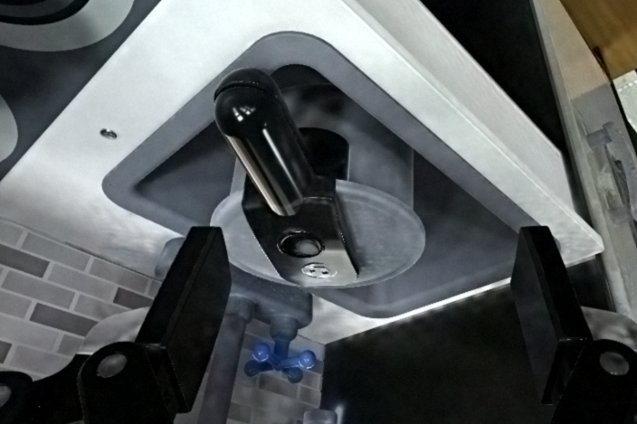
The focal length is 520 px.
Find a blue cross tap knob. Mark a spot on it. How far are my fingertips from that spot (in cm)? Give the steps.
Where the fingertips would meet: pixel (367, 232), depth ≈ 14.4 cm
Blue cross tap knob: pixel (263, 353), depth ≈ 36.6 cm
Ahead = object depth − fingertip depth = 36.6 − 14.4 = 22.2 cm
Right of the fingertips ≈ -7.8 cm
Down from the fingertips ≈ 10.5 cm
Distance = √(ahead² + right² + down²) = √(22.2² + (-7.8)² + 10.5²) = 25.8 cm
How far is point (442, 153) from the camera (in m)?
0.278
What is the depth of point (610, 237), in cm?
38.3
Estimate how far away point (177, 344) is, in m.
0.104
